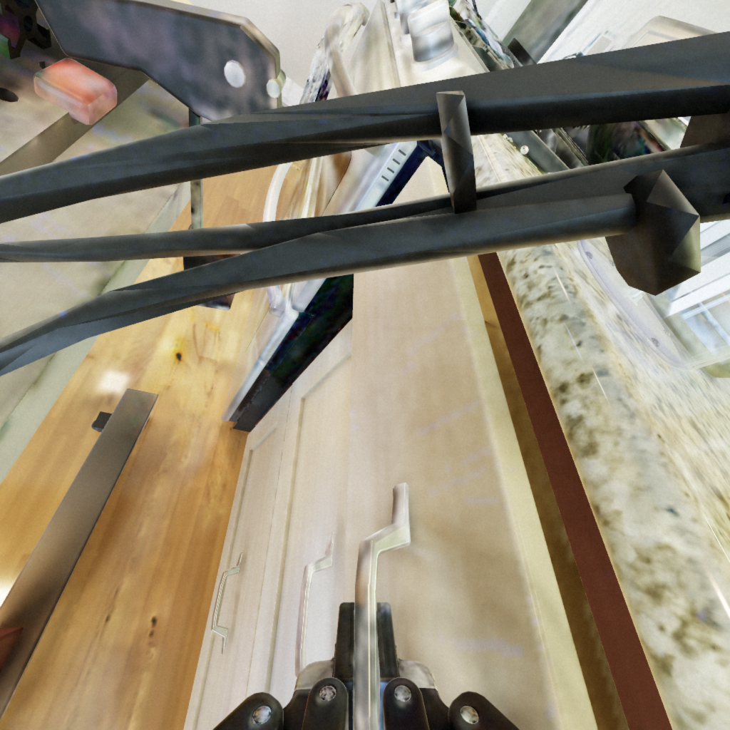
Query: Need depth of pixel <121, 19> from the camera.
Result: Depth: 9.6 cm.
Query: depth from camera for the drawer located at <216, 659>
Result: Looks like 52.6 cm.
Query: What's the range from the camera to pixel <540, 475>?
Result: It's about 30.9 cm away.
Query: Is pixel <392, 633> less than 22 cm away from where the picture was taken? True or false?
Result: True.
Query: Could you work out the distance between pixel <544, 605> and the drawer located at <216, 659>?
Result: Roughly 65.5 cm in a straight line.
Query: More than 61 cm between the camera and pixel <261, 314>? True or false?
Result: True.
